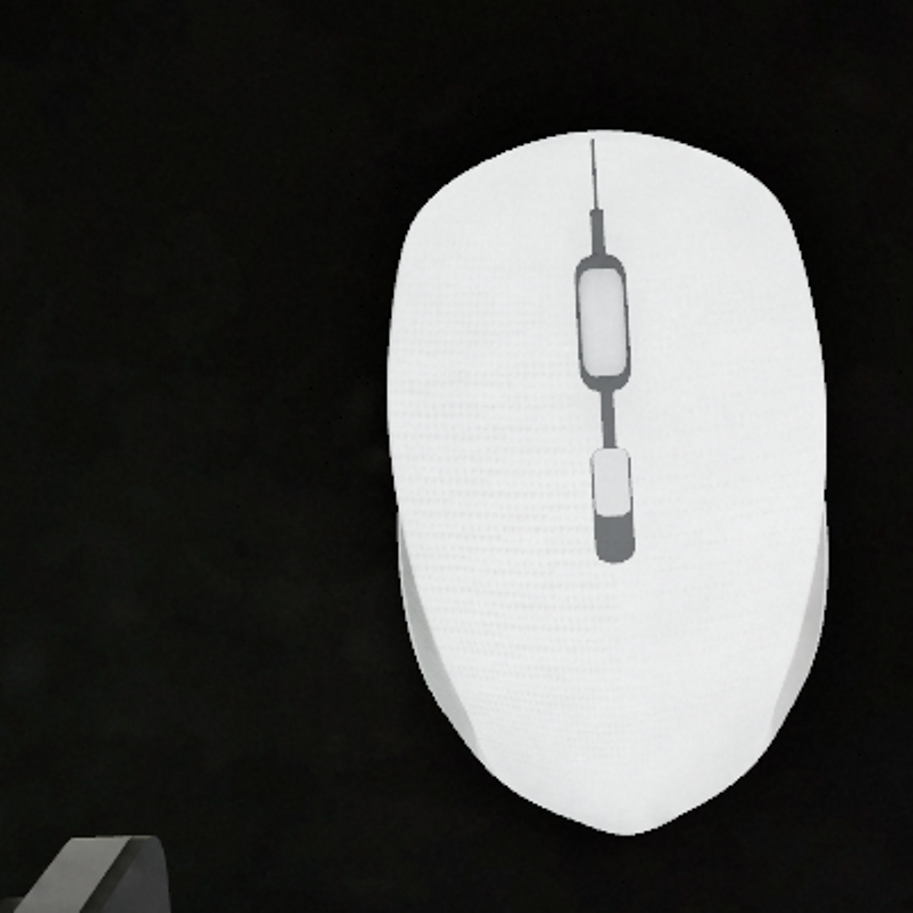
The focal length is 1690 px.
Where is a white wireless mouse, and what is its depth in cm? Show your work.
Position in the image: (581, 561)
Edges: (602, 132), (613, 832)
Span in pixels = sqrt((613 - 602)^2 + (832 - 132)^2) = 700 px
True span ≈ 9.7 cm
Depth = focal length * true span / span in pixels = 1690 * 9.7 / 700 = 23.4 cm
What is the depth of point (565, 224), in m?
0.227
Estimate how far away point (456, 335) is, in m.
0.229
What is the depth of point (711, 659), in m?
0.228
